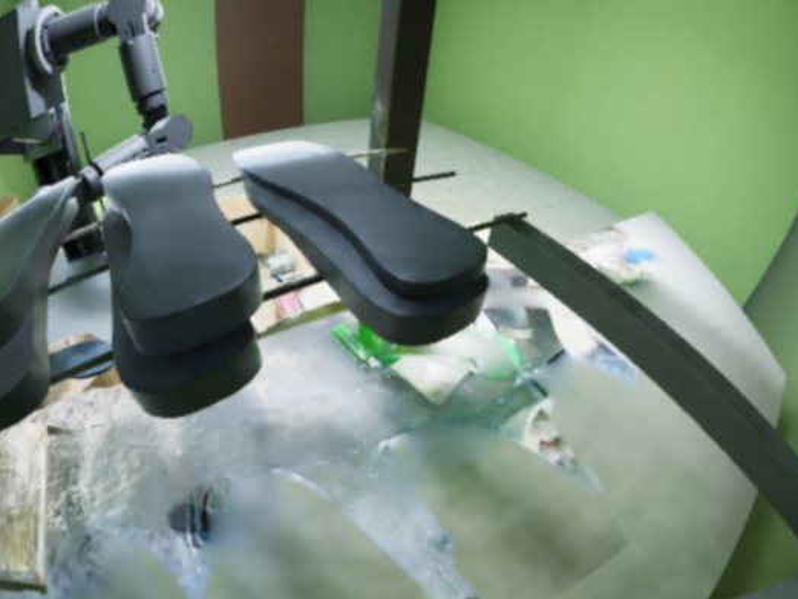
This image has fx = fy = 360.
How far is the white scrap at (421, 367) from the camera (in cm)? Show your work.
True span: about 7.6 cm
Edge pixels: (405, 356), (453, 390)
Span in the image = sqrt((453 - 405)^2 + (390 - 356)^2) = 59 px
Depth = focal length * true span / span in the image = 360 * 7.6 / 59 = 46.4 cm
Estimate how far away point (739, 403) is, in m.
0.142
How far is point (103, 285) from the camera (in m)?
0.810
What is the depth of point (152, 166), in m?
0.227
